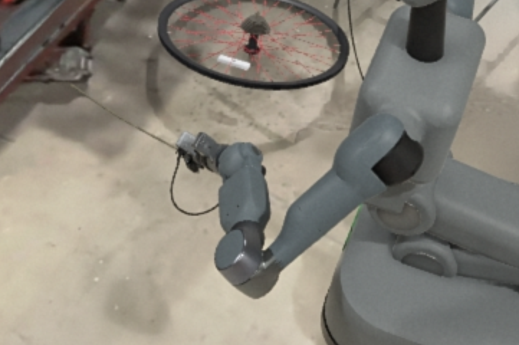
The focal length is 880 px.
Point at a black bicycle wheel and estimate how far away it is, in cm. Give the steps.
Location: (317, 15)
Opposite edges: (158, 23), (349, 55)
Size in the image = √((349 - 158)² + (55 - 23)²) = 194 px
Physical size ≈ 59.4 cm
Distance from the camera = focal length · physical size / size in the image = 880 · 59.4 / 194 = 269.4 cm
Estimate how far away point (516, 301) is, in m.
2.001
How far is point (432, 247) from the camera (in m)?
1.973
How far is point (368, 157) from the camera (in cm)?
157.1
